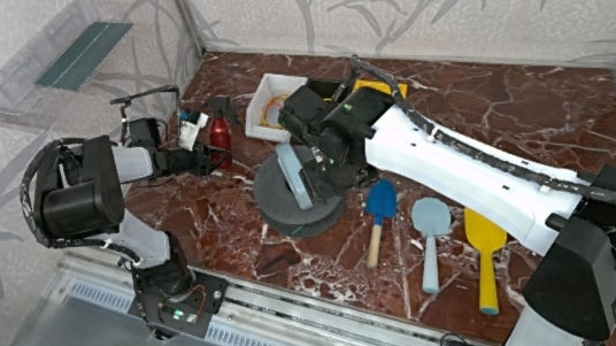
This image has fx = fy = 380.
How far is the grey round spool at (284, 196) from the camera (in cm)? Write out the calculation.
Physical size ≈ 19.9 cm
Edge pixels: (254, 178), (332, 226)
Size in pixels = √((332 - 254)² + (226 - 178)²) = 92 px
Distance = focal length · physical size / size in pixels = 380 · 19.9 / 92 = 82.2 cm
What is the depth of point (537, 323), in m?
0.408
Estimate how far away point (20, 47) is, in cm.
74.4
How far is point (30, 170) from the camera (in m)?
0.458
